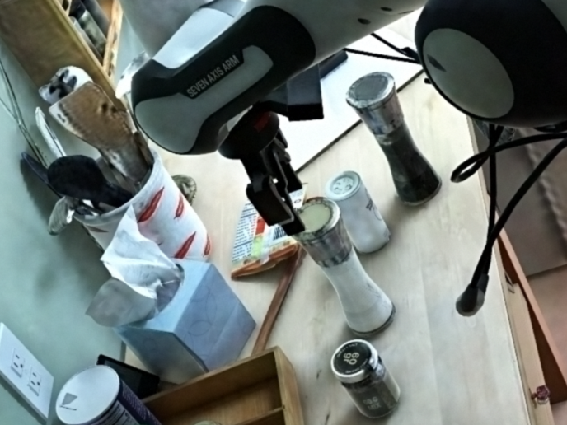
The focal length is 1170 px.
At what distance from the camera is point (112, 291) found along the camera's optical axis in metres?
1.402

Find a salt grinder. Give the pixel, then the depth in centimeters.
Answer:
(360, 311), 142.9 centimeters

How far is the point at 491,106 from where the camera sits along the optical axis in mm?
713

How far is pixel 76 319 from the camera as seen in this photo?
5.058 ft

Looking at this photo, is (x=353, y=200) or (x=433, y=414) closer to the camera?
(x=433, y=414)

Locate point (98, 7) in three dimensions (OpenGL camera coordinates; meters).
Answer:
(-0.281, 0.312, -1.777)

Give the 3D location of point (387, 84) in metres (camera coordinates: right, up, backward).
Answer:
(0.130, 0.160, -1.466)

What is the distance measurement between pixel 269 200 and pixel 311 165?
526mm

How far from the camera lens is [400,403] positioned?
4.478 feet

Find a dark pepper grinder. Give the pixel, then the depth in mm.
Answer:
(392, 140), 1508 mm

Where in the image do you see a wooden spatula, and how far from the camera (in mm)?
[100,118], 1569 mm

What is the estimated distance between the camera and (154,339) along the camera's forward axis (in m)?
1.456

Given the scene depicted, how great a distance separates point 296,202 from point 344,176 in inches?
5.40

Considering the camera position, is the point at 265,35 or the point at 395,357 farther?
the point at 395,357

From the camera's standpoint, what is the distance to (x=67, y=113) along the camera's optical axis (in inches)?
61.30

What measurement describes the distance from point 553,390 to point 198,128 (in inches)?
60.79

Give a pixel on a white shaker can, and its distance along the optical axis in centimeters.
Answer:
(354, 201), 148.9 centimeters

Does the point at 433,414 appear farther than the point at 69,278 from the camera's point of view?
No

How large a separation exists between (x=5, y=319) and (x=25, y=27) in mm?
429

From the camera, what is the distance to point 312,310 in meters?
1.527

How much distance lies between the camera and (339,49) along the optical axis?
89.1 cm
